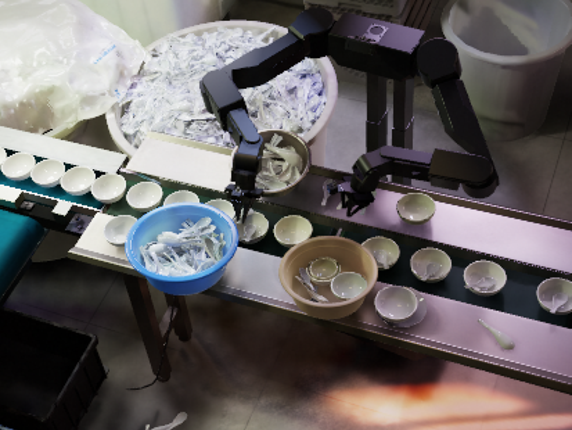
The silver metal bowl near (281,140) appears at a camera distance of 3.12 metres.
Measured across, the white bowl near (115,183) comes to 0.11 metres.
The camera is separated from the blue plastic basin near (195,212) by 2.94 metres.
